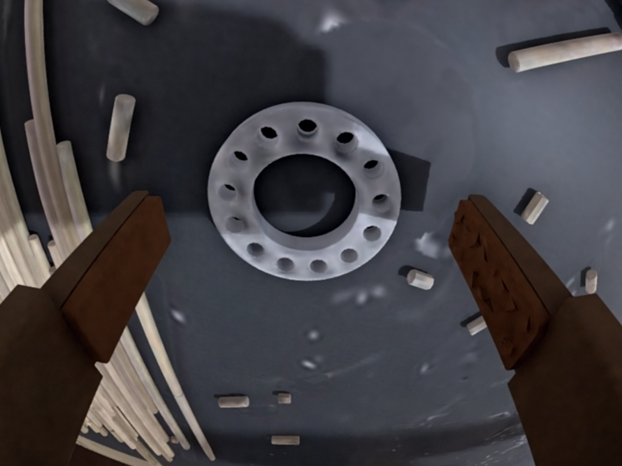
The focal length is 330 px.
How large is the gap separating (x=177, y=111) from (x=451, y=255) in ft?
0.265

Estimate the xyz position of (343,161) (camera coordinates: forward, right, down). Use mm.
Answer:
(67, 7, -15)

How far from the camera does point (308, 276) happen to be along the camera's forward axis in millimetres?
84

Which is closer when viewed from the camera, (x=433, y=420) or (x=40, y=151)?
(x=40, y=151)

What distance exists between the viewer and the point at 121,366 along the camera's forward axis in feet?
0.396

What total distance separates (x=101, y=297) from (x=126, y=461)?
1.114ft

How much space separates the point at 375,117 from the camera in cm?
6.8

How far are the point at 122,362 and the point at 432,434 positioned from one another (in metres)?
0.172

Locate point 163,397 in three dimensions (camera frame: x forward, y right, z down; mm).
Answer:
(141, -73, 83)

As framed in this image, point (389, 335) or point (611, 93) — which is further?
point (389, 335)

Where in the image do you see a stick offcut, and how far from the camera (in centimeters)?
(141, 5), 4.9 centimeters

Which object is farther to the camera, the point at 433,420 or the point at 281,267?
the point at 433,420

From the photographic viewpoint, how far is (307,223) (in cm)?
8.3

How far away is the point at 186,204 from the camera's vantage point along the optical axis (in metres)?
0.080

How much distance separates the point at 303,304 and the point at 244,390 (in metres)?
0.061

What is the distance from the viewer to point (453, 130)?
6.9cm

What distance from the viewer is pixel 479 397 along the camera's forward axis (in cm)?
14.2

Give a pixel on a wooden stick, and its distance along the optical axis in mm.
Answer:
(76,191), 74 mm

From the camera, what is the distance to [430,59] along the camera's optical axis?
0.198 feet
